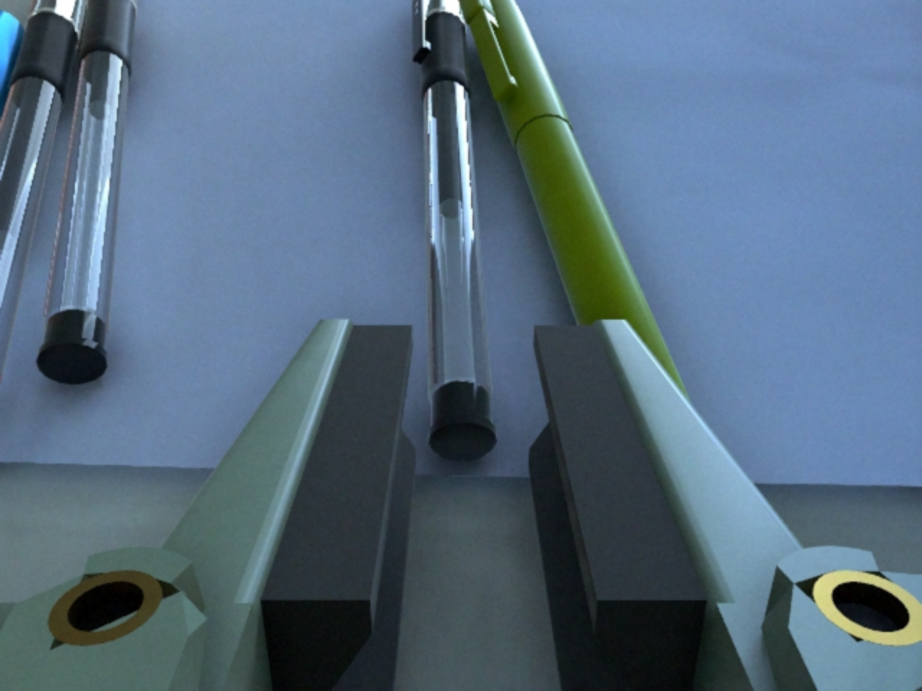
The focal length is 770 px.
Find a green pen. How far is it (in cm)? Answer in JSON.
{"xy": [553, 157], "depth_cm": 14.1}
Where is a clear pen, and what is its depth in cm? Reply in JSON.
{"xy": [98, 128], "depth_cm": 15.0}
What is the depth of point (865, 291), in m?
0.134
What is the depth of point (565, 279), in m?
0.128
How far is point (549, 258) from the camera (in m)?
0.140
